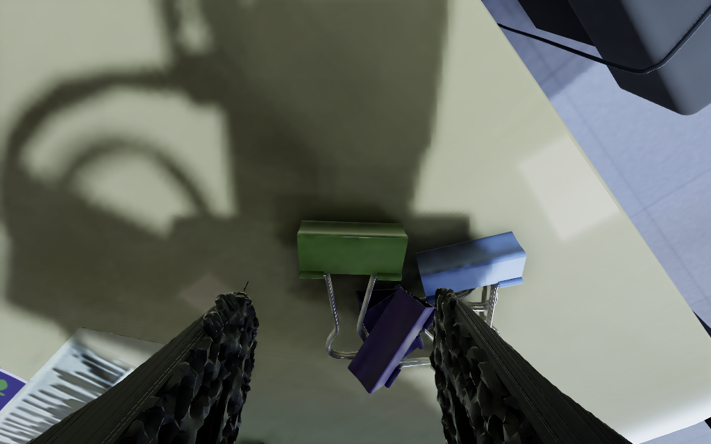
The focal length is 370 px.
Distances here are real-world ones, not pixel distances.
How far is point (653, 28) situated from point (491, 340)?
43.7cm

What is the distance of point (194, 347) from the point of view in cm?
6.1

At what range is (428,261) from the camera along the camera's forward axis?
11.9 centimetres

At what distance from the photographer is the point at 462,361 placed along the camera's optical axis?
0.066 m

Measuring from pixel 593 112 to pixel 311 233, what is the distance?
96.8 cm

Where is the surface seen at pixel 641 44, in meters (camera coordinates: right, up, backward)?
(0.287, 0.178, -0.368)

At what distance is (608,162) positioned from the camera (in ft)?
3.029

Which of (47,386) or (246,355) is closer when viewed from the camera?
(246,355)

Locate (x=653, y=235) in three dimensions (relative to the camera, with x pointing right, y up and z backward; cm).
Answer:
(85.9, -3.9, -105.7)

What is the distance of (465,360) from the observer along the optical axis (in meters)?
0.063

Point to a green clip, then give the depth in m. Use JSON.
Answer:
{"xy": [327, 252], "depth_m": 0.109}

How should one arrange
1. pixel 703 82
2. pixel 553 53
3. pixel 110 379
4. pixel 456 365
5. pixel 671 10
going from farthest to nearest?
pixel 553 53
pixel 703 82
pixel 671 10
pixel 110 379
pixel 456 365

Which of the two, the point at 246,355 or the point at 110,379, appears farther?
the point at 110,379

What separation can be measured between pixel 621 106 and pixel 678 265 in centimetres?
61.6

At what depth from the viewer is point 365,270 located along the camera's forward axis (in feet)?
0.376

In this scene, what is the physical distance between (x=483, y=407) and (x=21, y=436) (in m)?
0.250

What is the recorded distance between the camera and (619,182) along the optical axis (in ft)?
3.134

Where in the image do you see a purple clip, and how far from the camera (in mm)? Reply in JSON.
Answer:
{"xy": [407, 309], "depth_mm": 117}

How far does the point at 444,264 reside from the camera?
4.57 inches

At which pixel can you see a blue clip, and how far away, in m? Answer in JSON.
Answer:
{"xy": [462, 272], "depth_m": 0.114}
